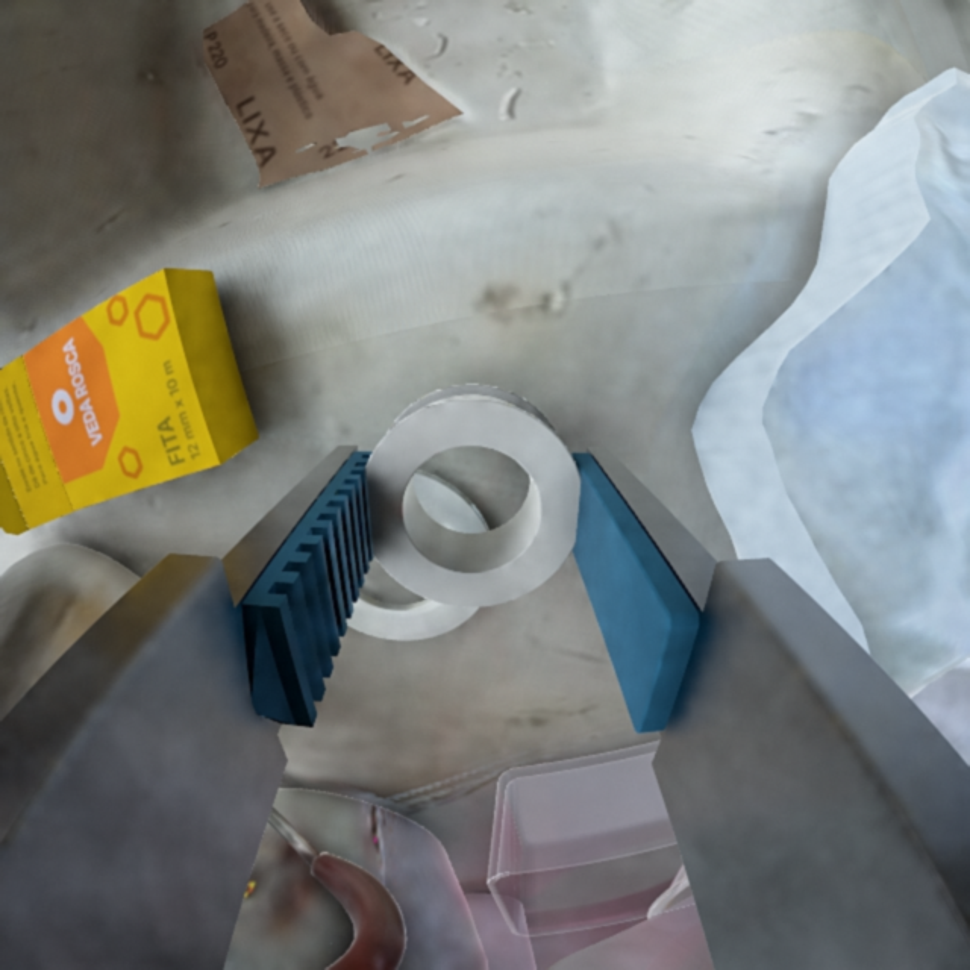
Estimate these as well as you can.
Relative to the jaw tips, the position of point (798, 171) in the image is higher.
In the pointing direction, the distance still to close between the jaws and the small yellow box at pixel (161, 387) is 7 mm.
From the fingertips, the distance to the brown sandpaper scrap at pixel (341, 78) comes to 224 mm.
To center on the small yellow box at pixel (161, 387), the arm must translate left.
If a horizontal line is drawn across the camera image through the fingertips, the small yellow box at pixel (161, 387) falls above it.
